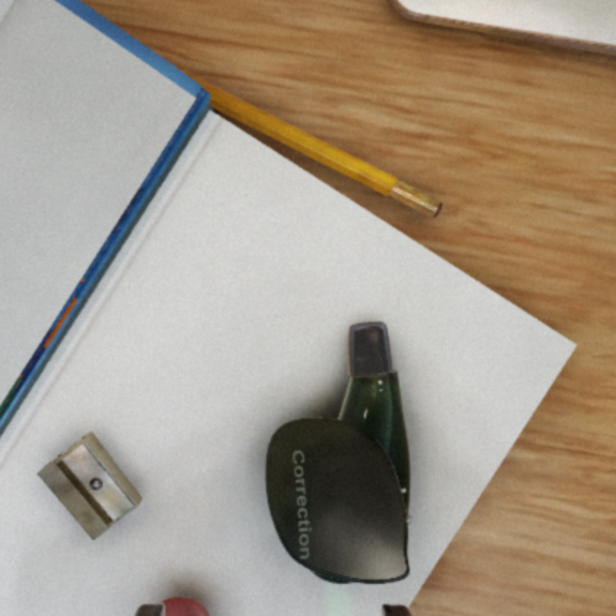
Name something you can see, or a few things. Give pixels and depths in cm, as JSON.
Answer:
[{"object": "pencil sharpener", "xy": [88, 502], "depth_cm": 22.4}, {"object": "dark green correction tape", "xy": [338, 471], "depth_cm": 21.9}, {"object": "yellow pencil", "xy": [335, 158], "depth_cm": 25.6}]

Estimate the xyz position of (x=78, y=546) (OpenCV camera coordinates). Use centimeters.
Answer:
(-8.0, 8.3, 23.3)

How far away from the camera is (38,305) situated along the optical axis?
22.3 centimetres

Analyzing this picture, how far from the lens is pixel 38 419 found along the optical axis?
0.755 feet

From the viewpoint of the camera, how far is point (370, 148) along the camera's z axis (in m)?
0.265

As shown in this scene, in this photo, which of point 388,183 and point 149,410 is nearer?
point 149,410

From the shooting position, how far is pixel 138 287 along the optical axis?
0.757ft

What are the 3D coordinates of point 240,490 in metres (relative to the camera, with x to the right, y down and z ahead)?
(-0.024, 0.063, 0.236)

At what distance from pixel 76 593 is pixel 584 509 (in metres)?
0.194

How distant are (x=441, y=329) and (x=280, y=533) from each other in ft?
0.284

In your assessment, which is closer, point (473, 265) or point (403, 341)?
point (403, 341)

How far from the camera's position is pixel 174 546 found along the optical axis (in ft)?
0.772

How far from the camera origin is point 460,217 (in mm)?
268

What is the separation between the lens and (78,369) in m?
0.230

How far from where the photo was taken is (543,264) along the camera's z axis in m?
0.271

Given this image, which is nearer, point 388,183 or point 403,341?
point 403,341

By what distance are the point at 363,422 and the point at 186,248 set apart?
0.274ft

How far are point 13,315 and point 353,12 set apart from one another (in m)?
0.170
